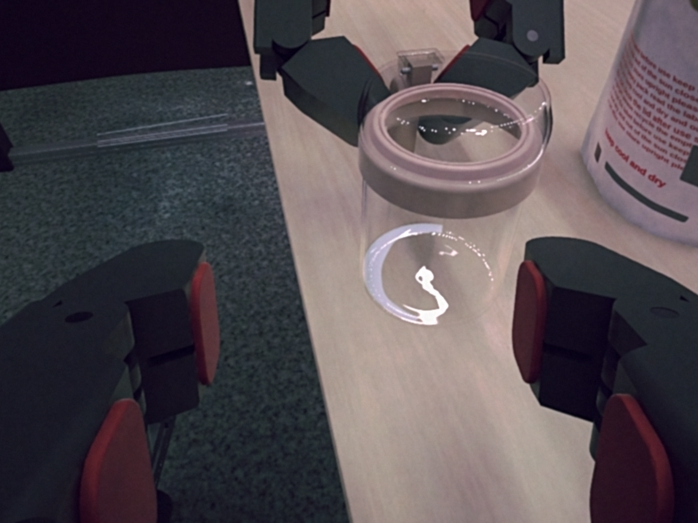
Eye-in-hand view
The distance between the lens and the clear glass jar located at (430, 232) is eight inches.
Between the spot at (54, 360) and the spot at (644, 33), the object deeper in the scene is the spot at (644, 33).
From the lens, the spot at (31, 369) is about four inches away.
